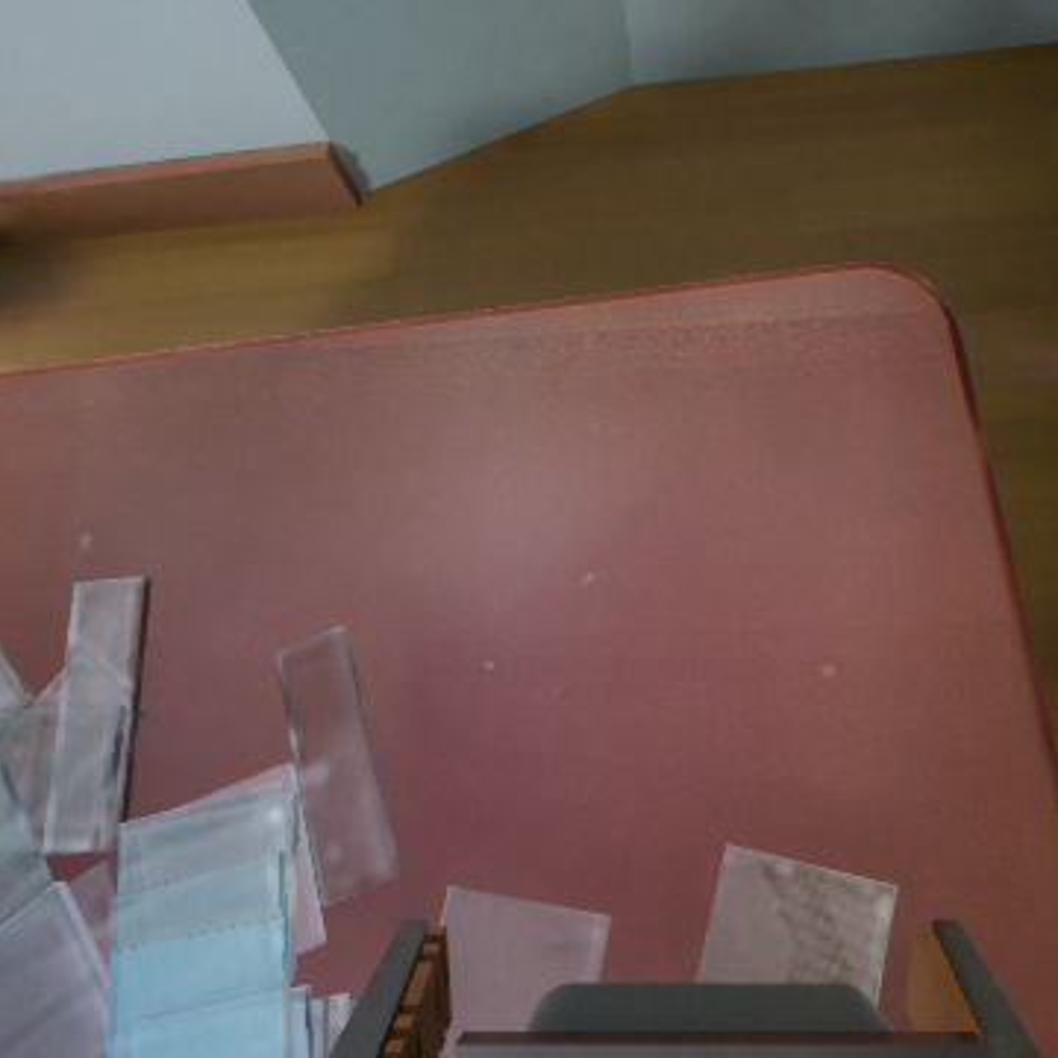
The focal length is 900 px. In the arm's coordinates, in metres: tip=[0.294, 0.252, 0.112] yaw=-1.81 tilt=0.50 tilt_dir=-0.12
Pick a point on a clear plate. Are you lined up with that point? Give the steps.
Clear plate: at (177, 847)
Going straight down, the gripper lands at: (700, 883)
Gap right in the image ≈ -0.151 m
Gap up in the image ≈ 0.012 m
Image right, in the arm's axes = (cos(yaw), sin(yaw)) = (cos(-1.81), sin(-1.81)) = (-0.237, -0.972)
Image up, in the arm's axes = (-sin(yaw), cos(yaw)) = (0.972, -0.237)
Move = gap right * image right + gap up * image up = -0.151 * (-0.237, -0.972) + 0.012 * (0.972, -0.237) = (0.047, 0.144) m
New position = tip + move = (0.294, 0.252) + (0.047, 0.144) = (0.341, 0.396) m
Length of the move = sqrt(0.047^2 + 0.144^2) = 0.151 m
Lined up (within 0.02 m)? 0.151 >= 0.02, so no
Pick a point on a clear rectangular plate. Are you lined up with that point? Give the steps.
Clear rectangular plate: at (101, 662)
Going straight down, the gripper lands at: (700, 883)
Gap right in the image ≈ -0.190 m
Gap up in the image ≈ 0.066 m
Image right, in the arm's axes = (cos(yaw), sin(yaw)) = (cos(-1.81), sin(-1.81)) = (-0.237, -0.972)
Image up, in the arm's axes = (-sin(yaw), cos(yaw)) = (0.972, -0.237)
Move = gap right * image right + gap up * image up = -0.190 * (-0.237, -0.972) + 0.066 * (0.972, -0.237) = (0.109, 0.169) m
New position = tip + move = (0.294, 0.252) + (0.109, 0.169) = (0.403, 0.421) m
Length of the move = sqrt(0.109^2 + 0.169^2) = 0.201 m
Lined up (within 0.02 m)? 0.201 >= 0.02, so no
